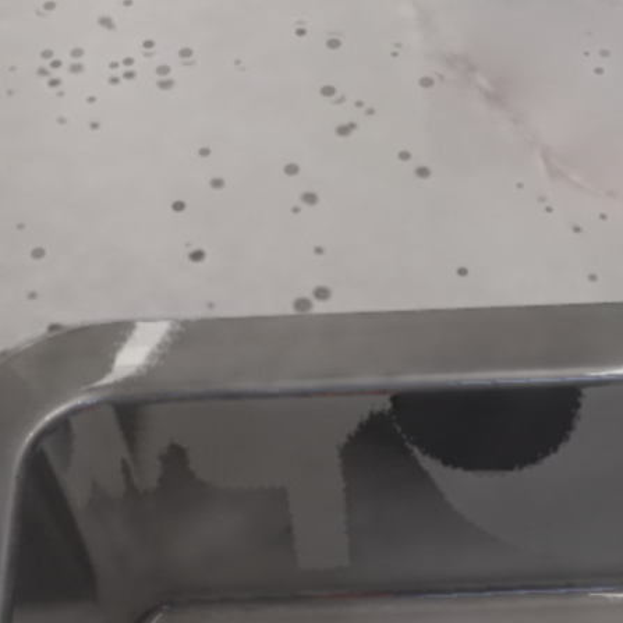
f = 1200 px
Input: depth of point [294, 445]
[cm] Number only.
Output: 20.1
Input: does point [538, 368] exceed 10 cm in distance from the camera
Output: Yes.
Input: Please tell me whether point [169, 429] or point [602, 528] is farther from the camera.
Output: point [602, 528]
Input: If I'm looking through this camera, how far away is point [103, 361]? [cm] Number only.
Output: 19.3
